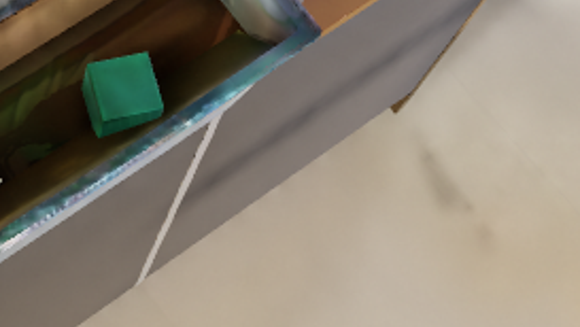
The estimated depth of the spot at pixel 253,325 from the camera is one hundred forty-three centimetres.
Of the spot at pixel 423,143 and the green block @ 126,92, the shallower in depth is the green block @ 126,92.
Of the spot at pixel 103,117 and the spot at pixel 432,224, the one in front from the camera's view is the spot at pixel 103,117.
